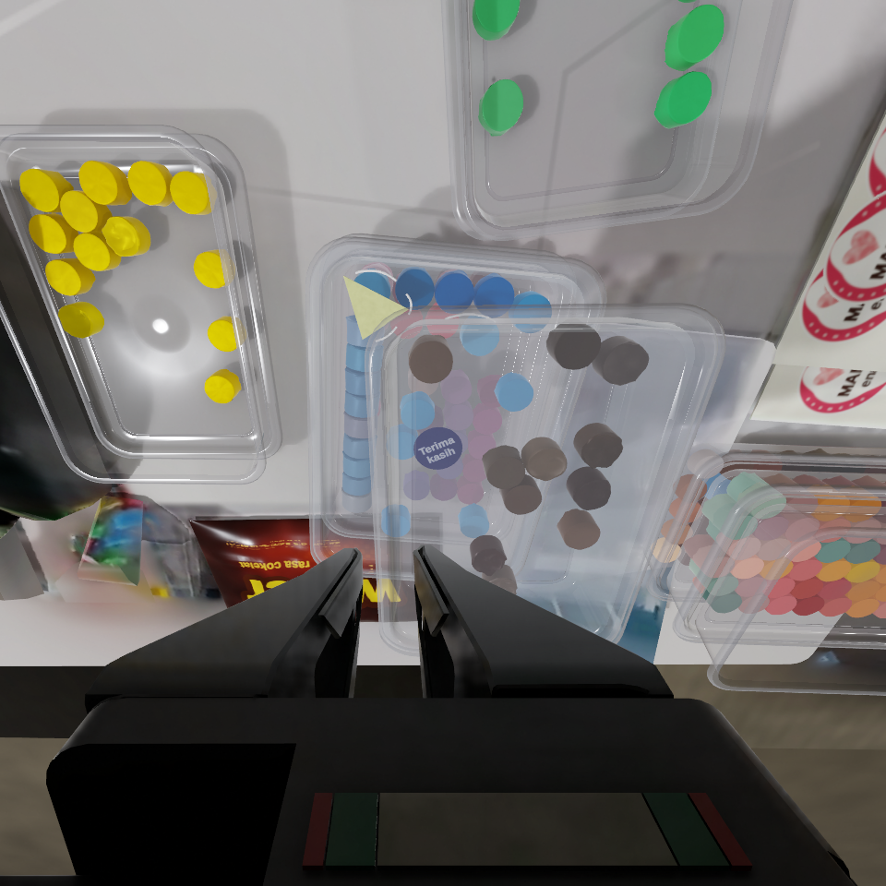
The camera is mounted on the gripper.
Move the jaws to point at the green sweet at (504, 113): how far each way in mm? Reply in plain English. -> 47 mm right and 156 mm up to line up with the green sweet at (504, 113).
Report the white sticker sheets at (802, 389)'s offset above or below the gripper's aim line in the gripper's frame. Report lengths in mm. Reply in plain English. -> About 32 mm up.
how far r the fingers from the clear plastic container at (843, 562)
Report lengths in mm. Reply in plain English. -> Approximately 271 mm.
sideways offset the white sticker sheets at (802, 389) vs gripper
Report lengths in mm. Reply in plain English. -> 245 mm right, roughly.
How far does the hand need to go straight ahead to be even with the green sweet at (504, 113) in mm? Reply in plain English. -> 102 mm from the fingertips.
How much farther forward along the gripper's axis is the white sticker sheets at (802, 389) than the fingertips in mm? Reply in plain English. -> Roughly 141 mm.
How far laterally do the gripper fingers have to travel to be aligned with the surface at (116, 513) in mm? Reply in plain English. -> Estimate: 190 mm left.
